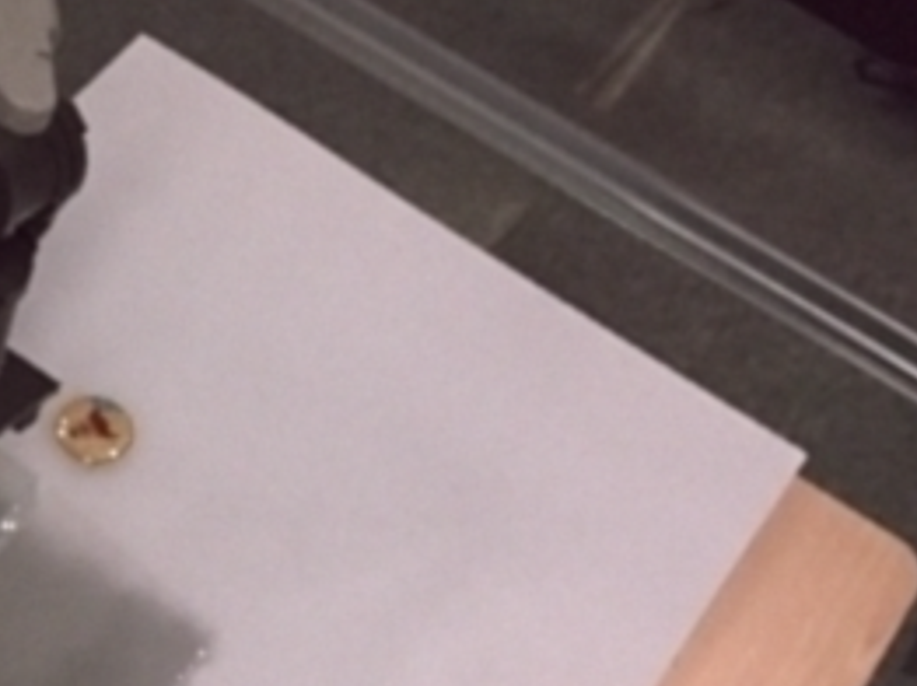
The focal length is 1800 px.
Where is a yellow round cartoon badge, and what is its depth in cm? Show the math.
Position in the image: (82, 435)
Opposite edges: (56, 430), (132, 430)
Span in pixels = 132 - 56 = 76 px
Physical span ≈ 4.3 cm
Depth = focal length * physical span / span in pixels = 1800 * 4.3 / 76 = 101.8 cm
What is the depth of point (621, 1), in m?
2.088
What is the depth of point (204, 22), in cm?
199.3
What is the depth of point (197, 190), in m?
1.105
